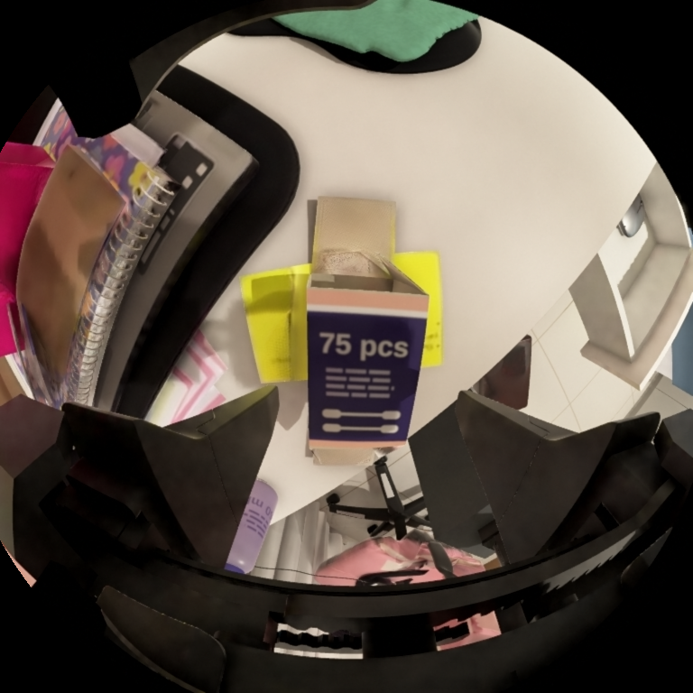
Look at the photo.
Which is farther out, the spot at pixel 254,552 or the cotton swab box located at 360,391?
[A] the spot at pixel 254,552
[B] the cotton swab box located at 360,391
A

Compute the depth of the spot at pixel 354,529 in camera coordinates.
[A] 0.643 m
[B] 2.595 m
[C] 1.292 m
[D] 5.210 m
C

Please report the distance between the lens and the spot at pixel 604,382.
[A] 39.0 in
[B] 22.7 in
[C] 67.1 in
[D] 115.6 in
A

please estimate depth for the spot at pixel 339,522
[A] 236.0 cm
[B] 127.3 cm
B

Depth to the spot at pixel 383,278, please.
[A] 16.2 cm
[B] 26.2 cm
A

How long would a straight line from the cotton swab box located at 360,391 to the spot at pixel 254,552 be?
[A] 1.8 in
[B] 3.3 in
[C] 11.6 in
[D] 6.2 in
D

